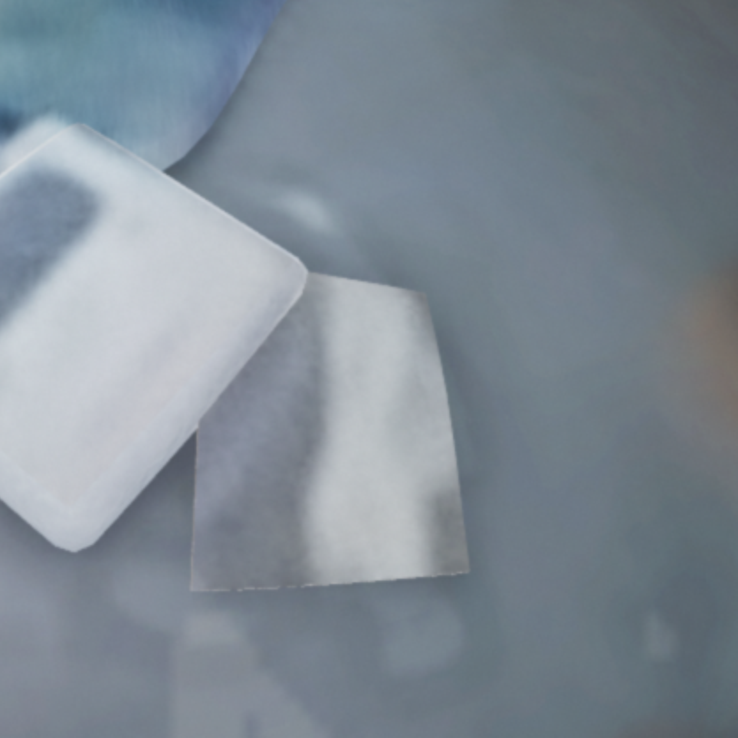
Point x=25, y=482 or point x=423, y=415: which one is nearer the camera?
point x=25, y=482
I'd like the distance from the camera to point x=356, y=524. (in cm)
10.7
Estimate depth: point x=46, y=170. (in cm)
10.7
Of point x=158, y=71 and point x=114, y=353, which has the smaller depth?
point x=114, y=353
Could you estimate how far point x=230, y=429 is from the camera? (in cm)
10.6
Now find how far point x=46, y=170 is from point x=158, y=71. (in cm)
3.1
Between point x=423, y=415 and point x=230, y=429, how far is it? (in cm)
3.0
